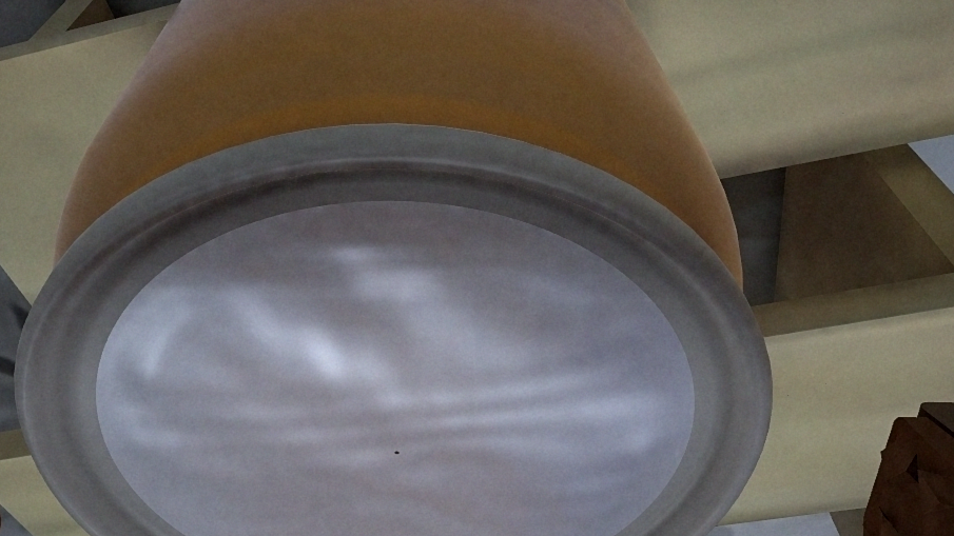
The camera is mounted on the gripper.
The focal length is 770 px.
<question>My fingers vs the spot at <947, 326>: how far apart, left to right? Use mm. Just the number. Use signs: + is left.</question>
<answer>-79</answer>
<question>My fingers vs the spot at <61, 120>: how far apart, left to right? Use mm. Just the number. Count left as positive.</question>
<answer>65</answer>
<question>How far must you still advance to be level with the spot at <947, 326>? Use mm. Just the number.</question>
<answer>54</answer>
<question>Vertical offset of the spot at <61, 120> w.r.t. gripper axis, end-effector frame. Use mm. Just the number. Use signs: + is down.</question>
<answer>-18</answer>
